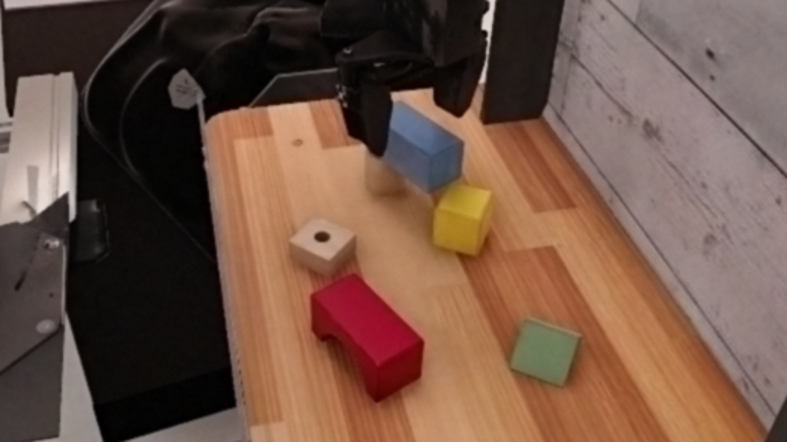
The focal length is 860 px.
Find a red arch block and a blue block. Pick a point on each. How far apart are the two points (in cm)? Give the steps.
Red arch block: pixel (387, 370), depth ≈ 41.6 cm
Blue block: pixel (429, 163), depth ≈ 49.8 cm
Gap in the image plane ≈ 10.7 cm
Depth gap = 49.8 − 41.6 = 8.2 cm
Straight-line distance = √(gap in the image plane² + depth gap²) = √(10.7² + 8.2²) = 13.5 cm
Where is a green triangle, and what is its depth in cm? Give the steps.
Location: (559, 352)
Opposite edges: (516, 343), (573, 362)
Size in pixels = √((573 − 516)² + (362 − 343)²) = 60 px
Physical size ≈ 3.0 cm
Distance = focal length × physical size / size in pixels = 860 × 3.0 / 60 = 43.0 cm
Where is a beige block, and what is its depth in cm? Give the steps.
Location: (337, 242)
Opposite edges: (296, 233), (349, 258)
Size in pixels = √((349 − 296)² + (258 − 233)²) = 59 px
Physical size ≈ 3.5 cm
Distance = focal length × physical size / size in pixels = 860 × 3.5 / 59 = 51.0 cm
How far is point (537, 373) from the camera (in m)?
0.439
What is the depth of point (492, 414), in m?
0.423
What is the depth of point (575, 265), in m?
0.507
